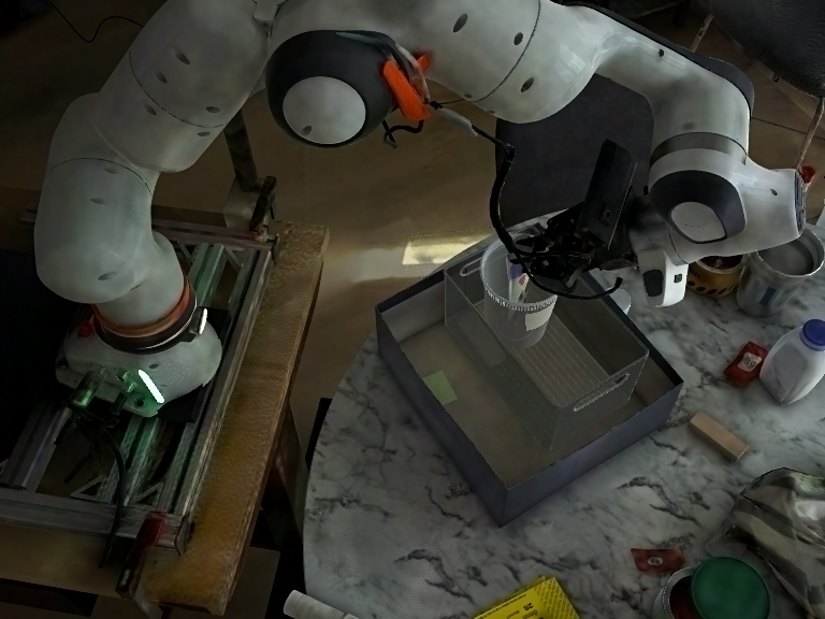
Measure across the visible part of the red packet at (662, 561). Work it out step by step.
Physical span ~ 6.3 cm
Edges: (633, 560), (686, 562)
Apparent span = sqrt((686 - 633)**2 + (562 - 560)**2) = 53 px
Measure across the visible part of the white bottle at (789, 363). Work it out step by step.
Physical span ~ 7.2 cm
Edges: (773, 347), (812, 387)
Apparent span = sqrt((812 - 773)**2 + (387 - 347)**2) = 56 px
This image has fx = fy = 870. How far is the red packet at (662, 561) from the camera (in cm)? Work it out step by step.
Distance from the camera = focal length * physical span / apparent span = 870 * 6.3 / 53 = 103.4 cm
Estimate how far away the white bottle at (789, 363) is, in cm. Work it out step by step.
Distance from the camera = focal length * physical span / apparent span = 870 * 7.2 / 56 = 111.9 cm
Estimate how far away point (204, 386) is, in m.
1.184
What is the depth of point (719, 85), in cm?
87.8
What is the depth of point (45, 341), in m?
1.274
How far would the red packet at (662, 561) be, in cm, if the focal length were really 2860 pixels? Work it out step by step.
Distance from the camera = focal length * physical span / apparent span = 2860 * 6.3 / 53 = 340.0 cm
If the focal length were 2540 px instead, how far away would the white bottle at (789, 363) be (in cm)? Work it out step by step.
Distance from the camera = focal length * physical span / apparent span = 2540 * 7.2 / 56 = 326.6 cm
